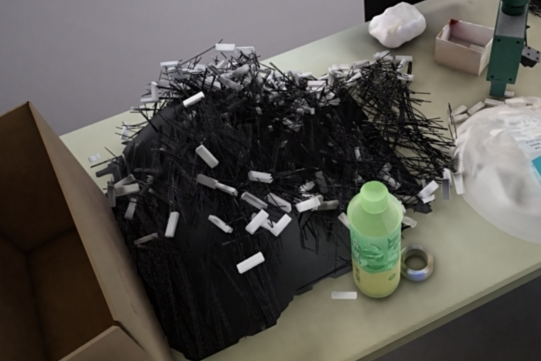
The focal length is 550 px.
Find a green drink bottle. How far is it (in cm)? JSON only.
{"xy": [378, 252], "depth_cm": 65.5}
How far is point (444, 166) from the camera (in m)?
0.883
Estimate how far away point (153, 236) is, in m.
0.723
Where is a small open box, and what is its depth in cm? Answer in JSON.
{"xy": [451, 54], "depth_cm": 102.3}
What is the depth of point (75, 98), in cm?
228.1
